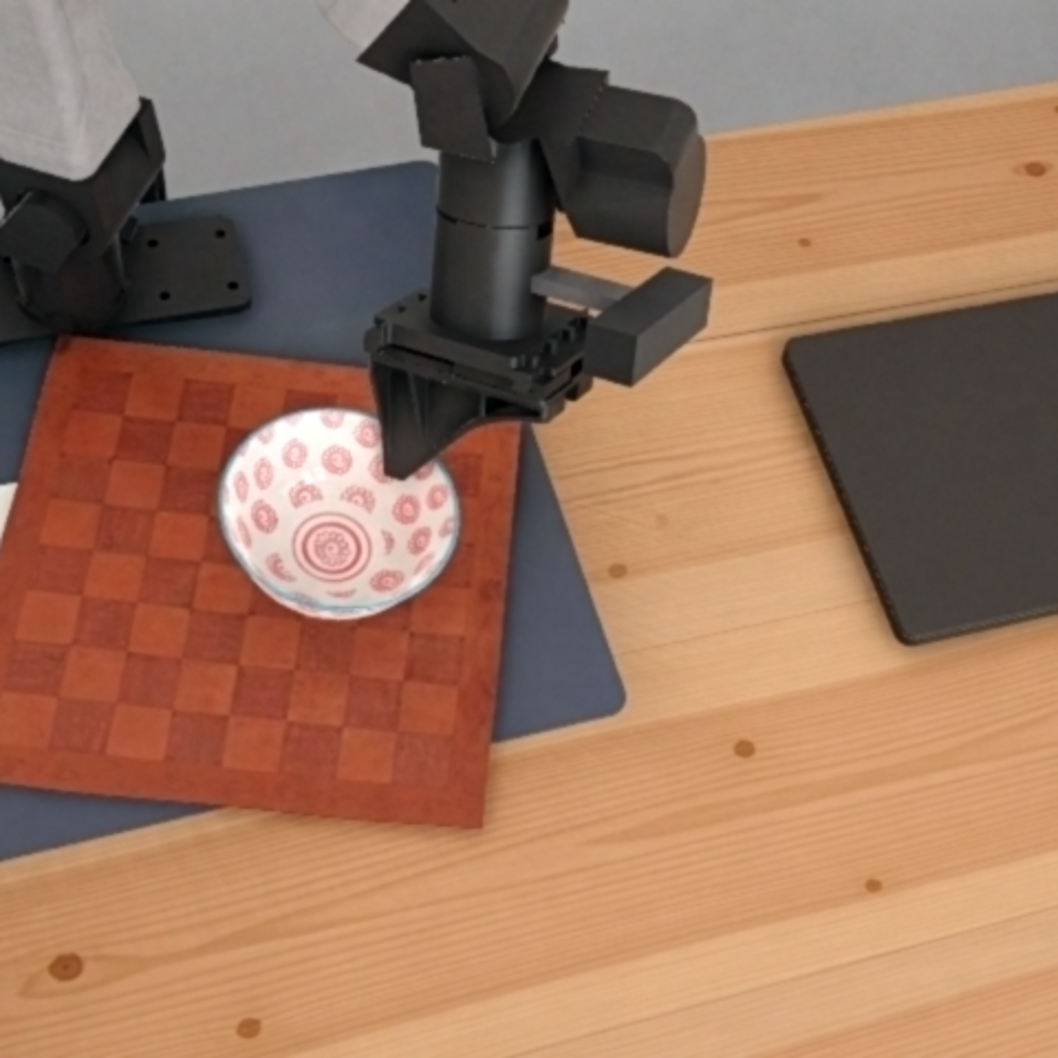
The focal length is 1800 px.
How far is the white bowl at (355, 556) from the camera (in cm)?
91.1
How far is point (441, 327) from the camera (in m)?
0.865
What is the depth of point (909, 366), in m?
1.108
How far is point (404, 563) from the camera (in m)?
0.936
